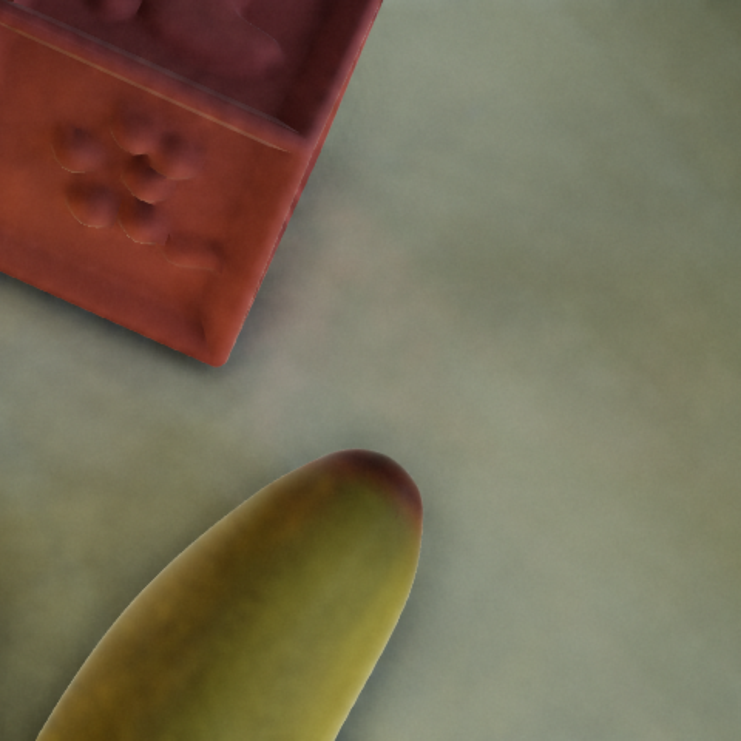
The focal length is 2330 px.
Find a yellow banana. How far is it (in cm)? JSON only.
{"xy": [286, 663], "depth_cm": 30.5}
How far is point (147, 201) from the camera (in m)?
0.351
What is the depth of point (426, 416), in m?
0.377
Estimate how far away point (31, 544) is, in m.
0.347
